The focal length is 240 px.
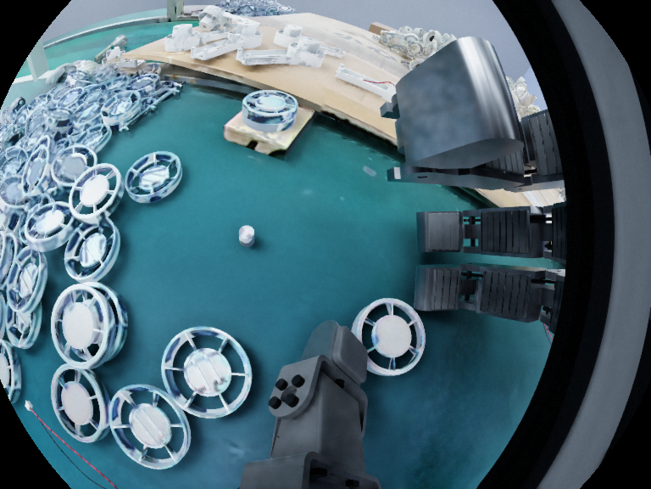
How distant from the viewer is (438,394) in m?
0.10

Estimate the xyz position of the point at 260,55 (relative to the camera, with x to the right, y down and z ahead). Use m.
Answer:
(-0.061, -0.178, 0.175)

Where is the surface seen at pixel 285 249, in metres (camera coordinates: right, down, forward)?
(-0.021, 0.002, 0.126)

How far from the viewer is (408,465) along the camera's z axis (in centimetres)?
8.2

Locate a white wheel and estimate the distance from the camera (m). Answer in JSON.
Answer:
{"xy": [395, 334], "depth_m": 0.109}

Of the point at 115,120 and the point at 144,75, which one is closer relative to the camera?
the point at 115,120

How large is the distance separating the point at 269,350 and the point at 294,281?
36 mm

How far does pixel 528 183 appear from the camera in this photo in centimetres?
6.4

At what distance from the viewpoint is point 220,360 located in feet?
0.29

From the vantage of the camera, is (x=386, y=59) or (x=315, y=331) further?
(x=386, y=59)

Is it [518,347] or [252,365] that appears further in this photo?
[518,347]

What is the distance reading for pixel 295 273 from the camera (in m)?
0.12

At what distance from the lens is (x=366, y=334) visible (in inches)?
4.48

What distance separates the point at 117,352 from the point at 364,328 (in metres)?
0.12

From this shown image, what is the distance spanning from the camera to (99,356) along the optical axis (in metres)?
0.06

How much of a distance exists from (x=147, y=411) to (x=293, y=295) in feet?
0.30

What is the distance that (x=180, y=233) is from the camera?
11.4 cm

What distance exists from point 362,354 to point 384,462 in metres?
0.06

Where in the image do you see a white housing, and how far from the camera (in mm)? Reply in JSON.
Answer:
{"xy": [253, 40], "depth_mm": 183}
